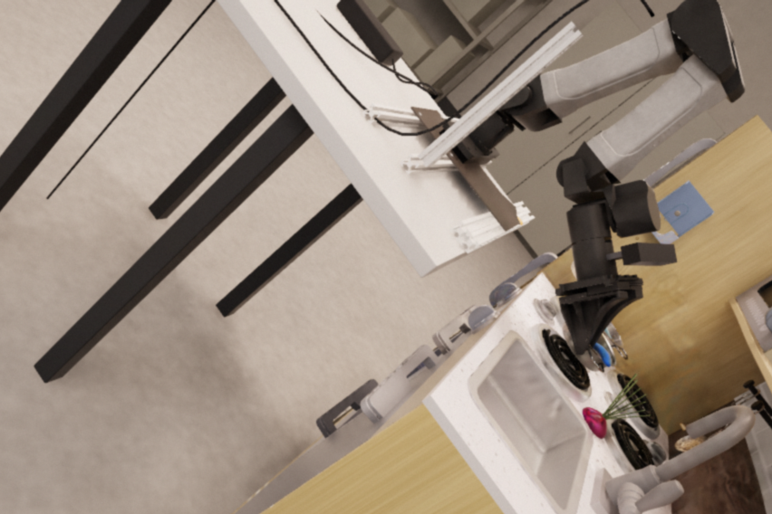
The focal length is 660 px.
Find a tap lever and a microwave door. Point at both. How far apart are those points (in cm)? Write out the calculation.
Tap lever: pixel (651, 499), depth ≈ 73.2 cm
Microwave door: pixel (770, 317), depth ≈ 88.5 cm
Offset across the image ≈ 28.7 cm
Depth offset = 88.5 − 73.2 = 15.3 cm
Total distance = √(offset across the image² + depth offset²) = √(28.7² + 15.3²) = 32.5 cm
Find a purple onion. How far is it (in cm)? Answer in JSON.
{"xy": [599, 423], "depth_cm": 93.0}
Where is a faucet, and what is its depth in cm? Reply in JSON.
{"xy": [715, 420], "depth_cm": 81.5}
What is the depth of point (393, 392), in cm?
85.9
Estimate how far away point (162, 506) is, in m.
1.062
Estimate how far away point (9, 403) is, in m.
0.975
